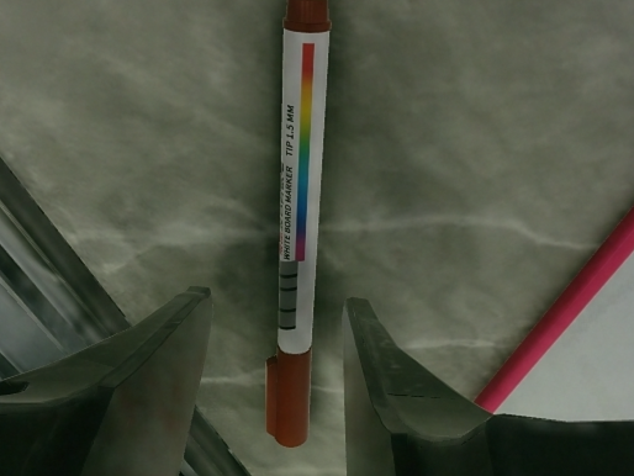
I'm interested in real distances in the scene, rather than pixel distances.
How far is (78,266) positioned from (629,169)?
0.161m

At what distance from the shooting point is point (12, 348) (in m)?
0.182

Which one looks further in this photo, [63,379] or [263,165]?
[263,165]

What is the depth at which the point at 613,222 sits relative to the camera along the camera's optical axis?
0.485 feet

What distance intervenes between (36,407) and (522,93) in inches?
4.70

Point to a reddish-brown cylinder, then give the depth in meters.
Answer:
(290,406), 0.174 meters

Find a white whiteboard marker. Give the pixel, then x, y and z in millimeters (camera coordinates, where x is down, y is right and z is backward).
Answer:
(311, 95), at (-32, -1, -124)

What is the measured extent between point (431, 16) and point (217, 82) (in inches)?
2.08

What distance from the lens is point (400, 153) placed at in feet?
0.462

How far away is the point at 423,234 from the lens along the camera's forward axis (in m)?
0.153

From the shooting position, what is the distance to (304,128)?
0.128 meters

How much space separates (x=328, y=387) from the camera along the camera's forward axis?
18.6cm

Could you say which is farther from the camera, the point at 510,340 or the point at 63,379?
the point at 510,340

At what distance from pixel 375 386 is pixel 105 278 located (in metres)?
0.108

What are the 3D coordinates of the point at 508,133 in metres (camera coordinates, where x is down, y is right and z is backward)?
(-0.026, 0.048, -0.137)

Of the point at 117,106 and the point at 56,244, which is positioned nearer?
the point at 117,106

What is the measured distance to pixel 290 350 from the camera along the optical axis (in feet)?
0.536

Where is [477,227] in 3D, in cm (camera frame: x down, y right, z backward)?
(-0.3, 4.4, -15.1)

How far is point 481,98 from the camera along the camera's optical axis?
5.21 inches
